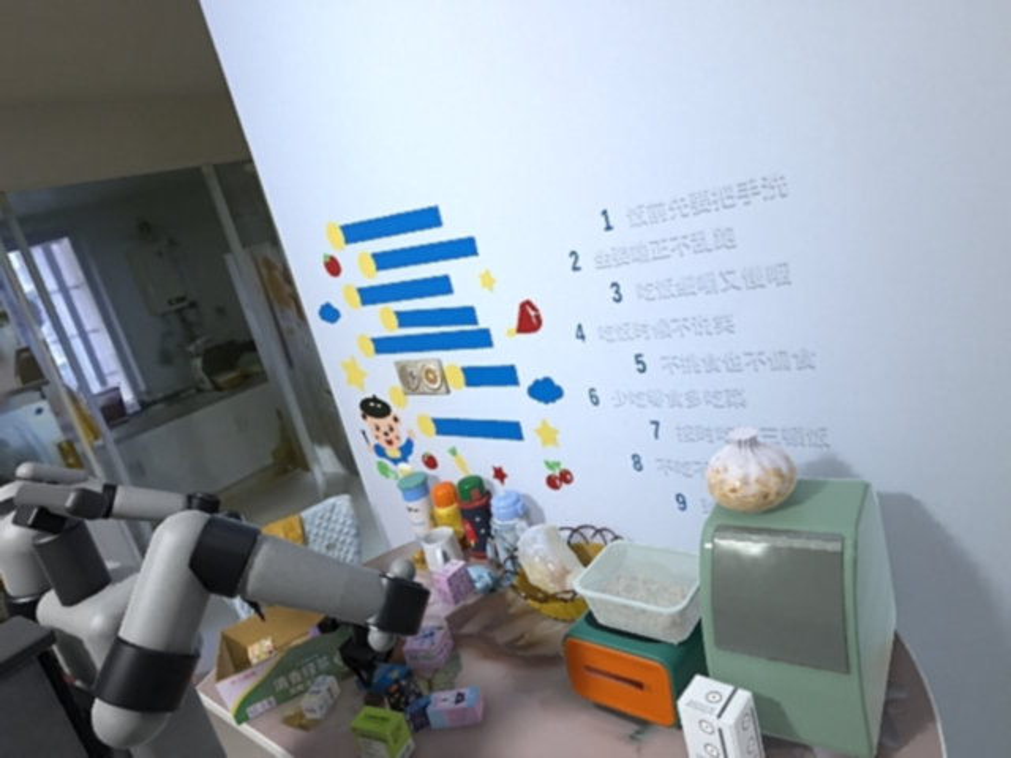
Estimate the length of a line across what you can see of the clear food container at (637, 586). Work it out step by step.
True size ~ 14.6 cm
Edge pixels: (631, 633), (646, 543)
Size in pixels = sqrt((646 - 631)**2 + (633 - 543)**2) = 91 px
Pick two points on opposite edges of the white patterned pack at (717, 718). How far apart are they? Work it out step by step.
True size ~ 9.4 cm
Edge pixels: (682, 725), (754, 711)
Size in pixels = sqrt((754 - 682)**2 + (725 - 711)**2) = 73 px
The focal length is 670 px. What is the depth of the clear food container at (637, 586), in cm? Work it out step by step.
Distance = focal length * true size / size in pixels = 670 * 14.6 / 91 = 107.5 cm
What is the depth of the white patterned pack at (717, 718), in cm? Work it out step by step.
Distance = focal length * true size / size in pixels = 670 * 9.4 / 73 = 86.3 cm
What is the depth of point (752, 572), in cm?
88.9
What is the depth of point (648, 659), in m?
0.962
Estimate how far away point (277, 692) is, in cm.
127.4
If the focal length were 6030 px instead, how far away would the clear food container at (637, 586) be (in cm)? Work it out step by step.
Distance = focal length * true size / size in pixels = 6030 * 14.6 / 91 = 967.5 cm
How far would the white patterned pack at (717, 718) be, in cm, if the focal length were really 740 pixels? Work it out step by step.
Distance = focal length * true size / size in pixels = 740 * 9.4 / 73 = 95.3 cm
